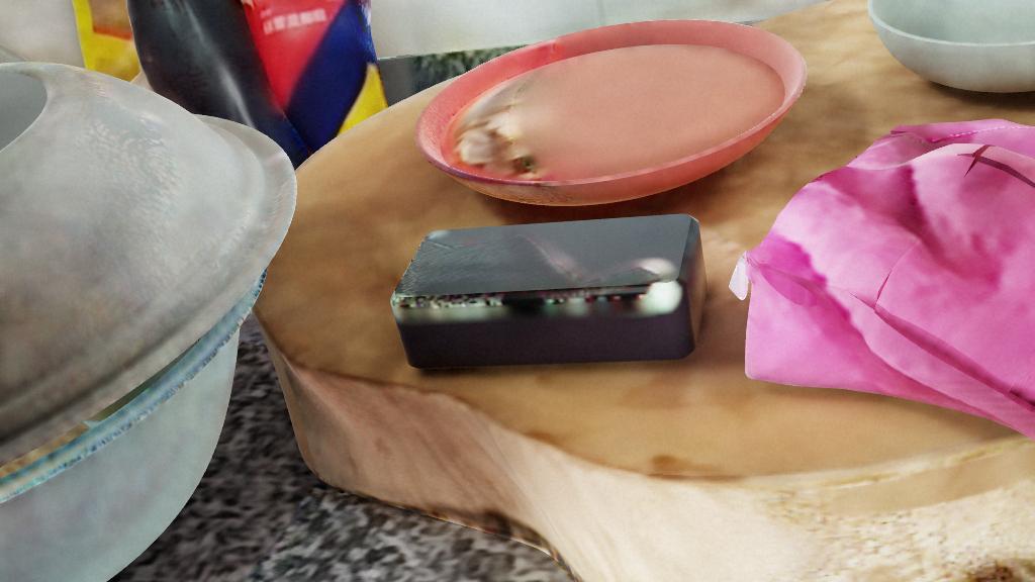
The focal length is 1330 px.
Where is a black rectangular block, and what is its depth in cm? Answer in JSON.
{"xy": [522, 295], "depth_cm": 46.3}
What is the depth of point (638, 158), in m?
0.558
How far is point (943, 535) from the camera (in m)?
0.417
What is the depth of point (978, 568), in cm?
42.7
